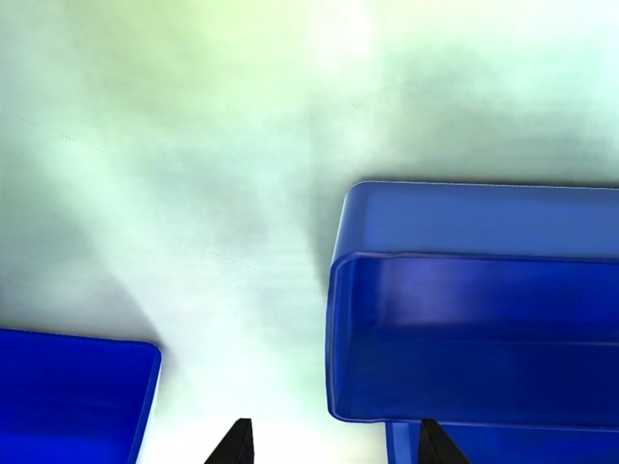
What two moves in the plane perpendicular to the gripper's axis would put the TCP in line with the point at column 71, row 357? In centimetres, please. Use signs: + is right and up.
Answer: [-9.9, -3.4]
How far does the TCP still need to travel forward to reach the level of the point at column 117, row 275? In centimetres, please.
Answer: 6.3
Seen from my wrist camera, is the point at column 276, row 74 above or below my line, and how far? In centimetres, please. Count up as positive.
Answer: +7.6
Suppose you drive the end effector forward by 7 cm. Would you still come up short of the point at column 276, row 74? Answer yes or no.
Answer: no
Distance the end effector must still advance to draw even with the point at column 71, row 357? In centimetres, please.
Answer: 6.9
